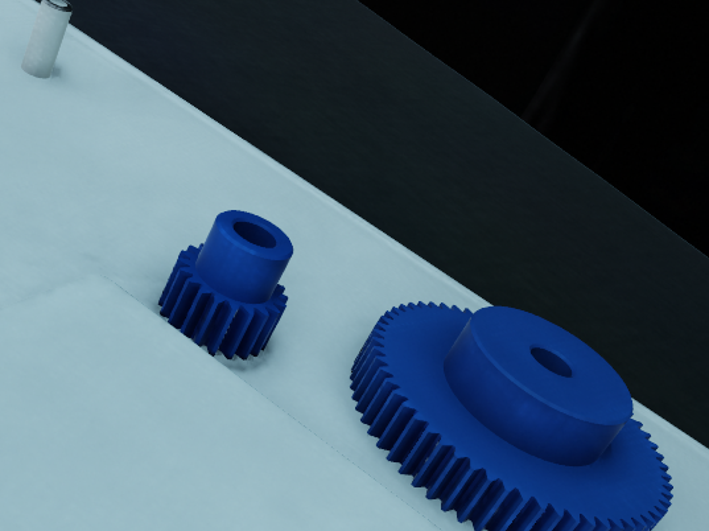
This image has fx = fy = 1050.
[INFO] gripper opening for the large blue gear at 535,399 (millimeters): 60
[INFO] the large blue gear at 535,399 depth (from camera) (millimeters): 180
